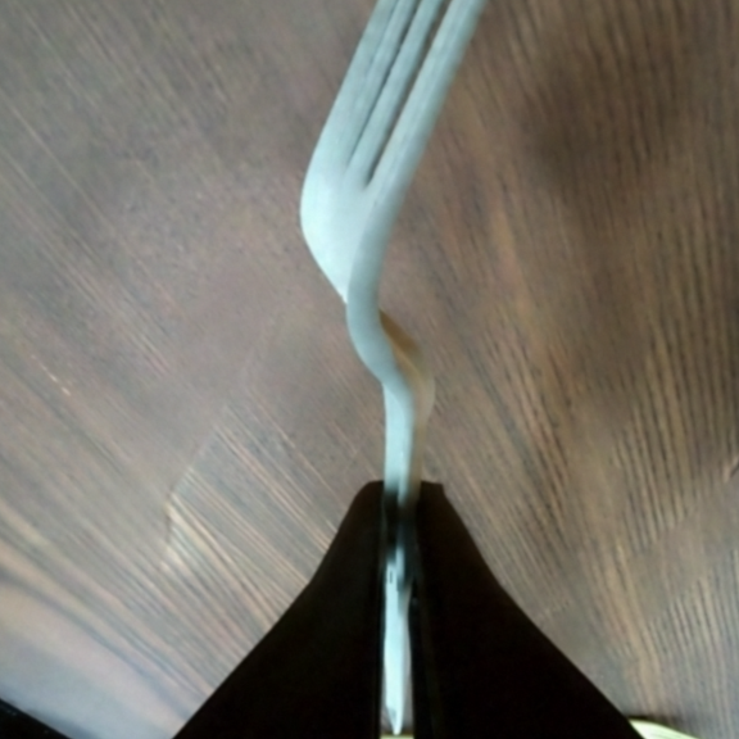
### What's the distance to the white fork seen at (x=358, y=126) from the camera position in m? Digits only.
0.054

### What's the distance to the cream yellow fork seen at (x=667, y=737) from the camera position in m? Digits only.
0.233

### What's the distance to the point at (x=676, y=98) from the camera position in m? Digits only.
0.098

